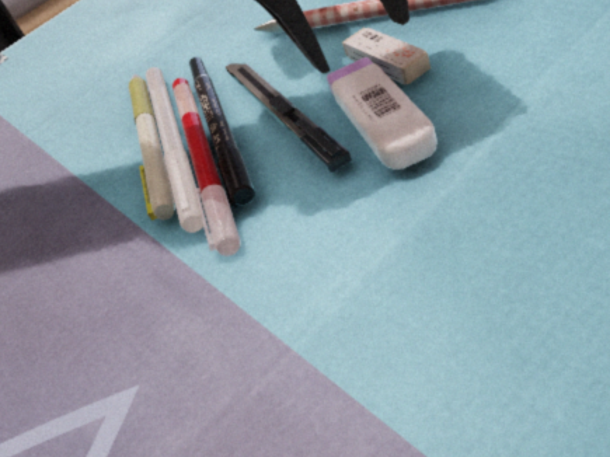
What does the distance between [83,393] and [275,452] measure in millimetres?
87

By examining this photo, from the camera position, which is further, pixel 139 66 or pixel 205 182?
pixel 139 66

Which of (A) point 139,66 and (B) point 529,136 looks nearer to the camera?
(B) point 529,136

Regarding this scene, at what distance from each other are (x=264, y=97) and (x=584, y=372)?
21.4 centimetres

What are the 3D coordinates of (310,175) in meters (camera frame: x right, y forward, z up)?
(0.002, 0.302, 0.024)

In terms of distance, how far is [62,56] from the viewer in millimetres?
484

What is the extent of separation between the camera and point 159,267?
0.290 m

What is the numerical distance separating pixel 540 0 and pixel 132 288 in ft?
0.810

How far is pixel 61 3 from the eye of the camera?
1341mm

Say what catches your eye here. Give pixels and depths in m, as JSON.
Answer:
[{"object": "small white patterned eraser", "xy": [401, 60], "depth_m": 0.325}, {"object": "red gel pen", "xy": [208, 174], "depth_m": 0.308}, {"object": "white green pen", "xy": [150, 147], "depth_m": 0.339}]

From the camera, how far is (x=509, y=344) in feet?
0.702

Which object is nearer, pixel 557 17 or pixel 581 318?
pixel 581 318

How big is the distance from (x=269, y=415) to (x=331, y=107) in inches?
6.67

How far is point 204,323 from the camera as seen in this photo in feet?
0.850

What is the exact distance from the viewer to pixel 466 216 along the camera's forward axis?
25.7 cm

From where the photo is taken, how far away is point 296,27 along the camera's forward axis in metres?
0.255

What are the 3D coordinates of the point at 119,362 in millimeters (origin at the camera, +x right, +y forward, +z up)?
(-73, 258, -53)

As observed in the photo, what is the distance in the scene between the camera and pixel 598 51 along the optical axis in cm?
30.2
